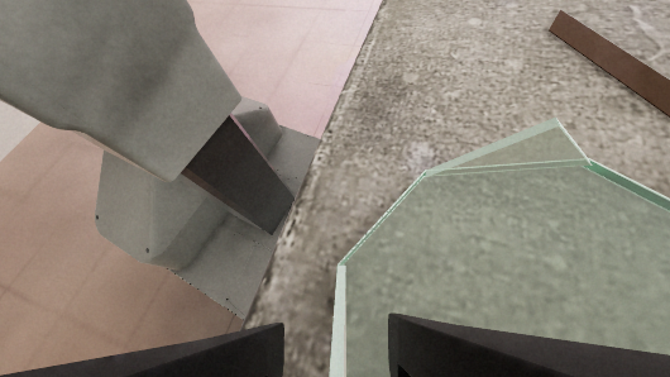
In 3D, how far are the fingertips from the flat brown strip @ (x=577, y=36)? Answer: ~7.5in
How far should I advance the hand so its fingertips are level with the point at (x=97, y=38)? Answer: ~5.7in
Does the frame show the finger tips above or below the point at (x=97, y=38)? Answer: below
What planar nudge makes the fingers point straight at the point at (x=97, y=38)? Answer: 8.7in to the left, 7.1in up
